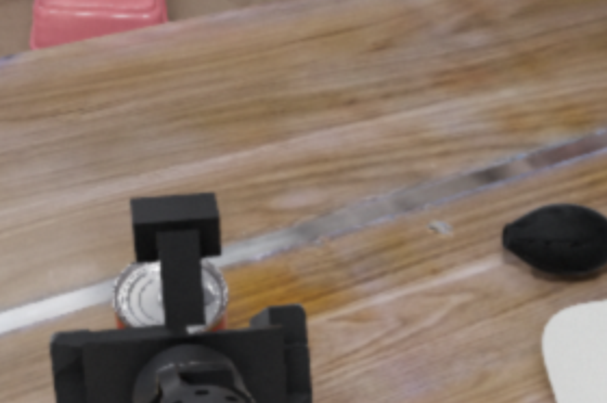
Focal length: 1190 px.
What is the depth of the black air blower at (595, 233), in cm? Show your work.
Real size ≈ 4.3 cm
Endpoints: (595, 210), (595, 270)
Size in pixels = 270 - 210 = 60 px
Distance = focal length × real size / size in pixels = 1190 × 4.3 / 60 = 85.3 cm
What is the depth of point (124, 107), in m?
0.95
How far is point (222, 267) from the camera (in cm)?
85.0
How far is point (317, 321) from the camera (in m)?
0.83
